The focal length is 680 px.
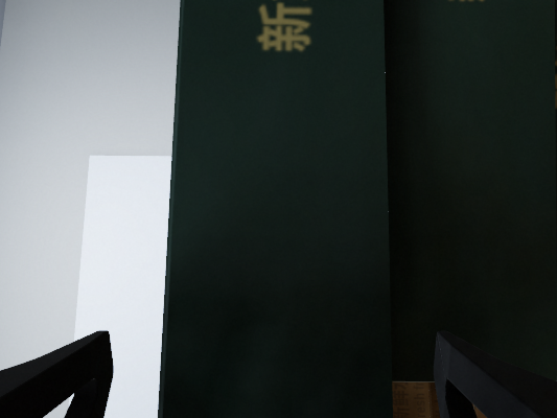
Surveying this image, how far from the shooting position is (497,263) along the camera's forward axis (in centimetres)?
24.1

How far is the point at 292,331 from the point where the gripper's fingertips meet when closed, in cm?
0.9

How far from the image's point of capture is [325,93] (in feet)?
0.696

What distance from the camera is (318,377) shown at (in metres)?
0.192

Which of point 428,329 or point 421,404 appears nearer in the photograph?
point 428,329

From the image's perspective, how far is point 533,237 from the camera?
241 mm

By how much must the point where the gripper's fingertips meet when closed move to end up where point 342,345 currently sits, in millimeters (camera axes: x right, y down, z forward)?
(20, 0, 5)

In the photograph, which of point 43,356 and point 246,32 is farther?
point 246,32

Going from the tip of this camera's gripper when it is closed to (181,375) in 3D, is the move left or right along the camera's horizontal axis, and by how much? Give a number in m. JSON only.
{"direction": "left", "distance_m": 0.026}

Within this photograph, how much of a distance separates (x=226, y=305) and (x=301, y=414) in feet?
0.122

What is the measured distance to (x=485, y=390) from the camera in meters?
0.142

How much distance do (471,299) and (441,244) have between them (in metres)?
0.022

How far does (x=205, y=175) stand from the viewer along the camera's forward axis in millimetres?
207

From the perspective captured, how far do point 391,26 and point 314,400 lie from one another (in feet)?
0.445

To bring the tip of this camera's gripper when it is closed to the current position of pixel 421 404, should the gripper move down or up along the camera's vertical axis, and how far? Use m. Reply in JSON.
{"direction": "down", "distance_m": 0.254}

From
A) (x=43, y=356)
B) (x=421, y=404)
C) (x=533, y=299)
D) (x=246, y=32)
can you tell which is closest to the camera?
(x=43, y=356)

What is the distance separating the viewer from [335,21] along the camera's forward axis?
21.8 centimetres

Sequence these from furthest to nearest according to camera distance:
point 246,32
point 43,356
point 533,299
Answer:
point 533,299, point 246,32, point 43,356

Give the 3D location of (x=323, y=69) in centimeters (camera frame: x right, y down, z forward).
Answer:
(1.4, -4.4, 21.4)

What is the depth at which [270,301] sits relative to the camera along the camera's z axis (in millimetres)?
198

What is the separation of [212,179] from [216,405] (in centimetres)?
6.6

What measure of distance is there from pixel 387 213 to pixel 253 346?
0.182 feet

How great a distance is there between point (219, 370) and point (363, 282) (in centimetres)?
4.8

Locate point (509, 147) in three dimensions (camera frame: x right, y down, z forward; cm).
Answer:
(8.3, -2.2, 24.3)

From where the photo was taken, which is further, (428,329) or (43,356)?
(428,329)

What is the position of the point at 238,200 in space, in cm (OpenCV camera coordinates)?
(-1.2, -0.3, 20.5)

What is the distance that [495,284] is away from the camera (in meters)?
0.241
